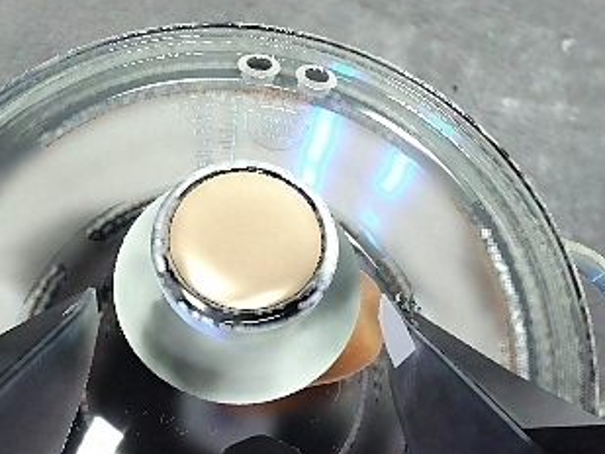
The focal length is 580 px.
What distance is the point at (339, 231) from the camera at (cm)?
17.4 centimeters from the camera.

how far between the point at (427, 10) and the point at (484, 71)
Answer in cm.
Around 6.7 centimeters.

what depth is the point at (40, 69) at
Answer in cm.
Maybe 21.3 centimeters.

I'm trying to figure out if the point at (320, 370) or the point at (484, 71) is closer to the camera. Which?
The closer one is the point at (320, 370).

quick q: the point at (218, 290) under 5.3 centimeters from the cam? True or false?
false

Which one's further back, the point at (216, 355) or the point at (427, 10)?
The more distant is the point at (427, 10).

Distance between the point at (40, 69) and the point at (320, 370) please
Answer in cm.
About 15.3 centimeters apart.

